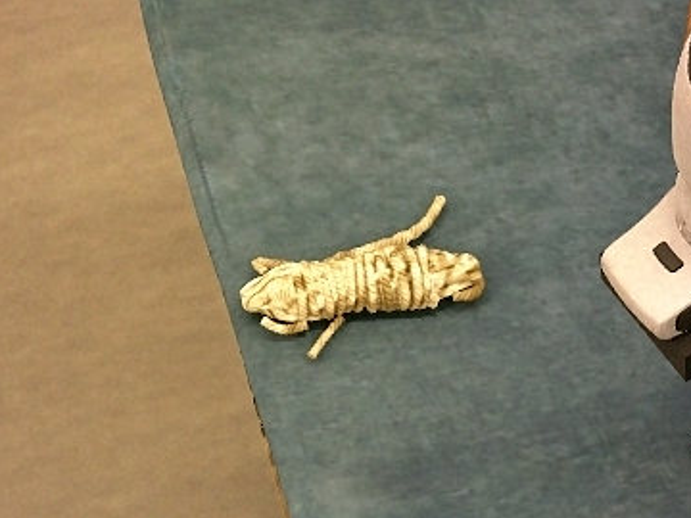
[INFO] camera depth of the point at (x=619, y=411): 1.70 m.
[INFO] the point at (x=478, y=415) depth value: 1.70 m.
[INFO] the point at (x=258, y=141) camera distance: 1.88 m.
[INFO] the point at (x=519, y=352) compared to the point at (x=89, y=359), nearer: The point at (x=519, y=352).
